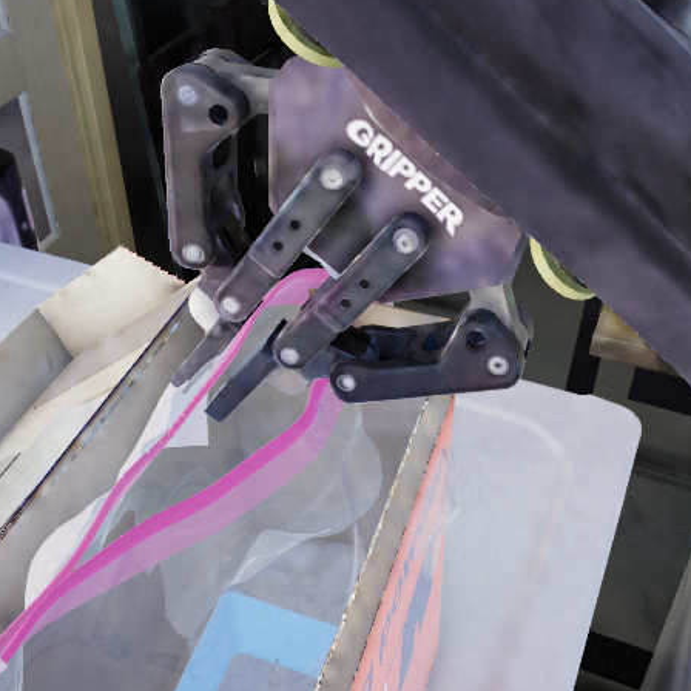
More than 22 centimeters between the camera and the spot at column 218, row 395? Yes or no?
yes
How far apart, point to point, are the spot at column 218, row 395 and the spot at column 619, row 668? Answer in cm.
around 122.9 centimeters
between the spot at column 512, row 545 and the spot at column 403, row 130 which is further from camera
the spot at column 512, row 545
Checking: how far is the spot at column 619, row 668 from my camera right now? Answer in cm.
around 135.4 centimeters
From where the camera sits, does the spot at column 119, row 520 lie nearer than the spot at column 647, row 71? Yes or no?
no
please estimate depth for the spot at column 623, row 437
Answer in cm.
around 59.0 centimeters
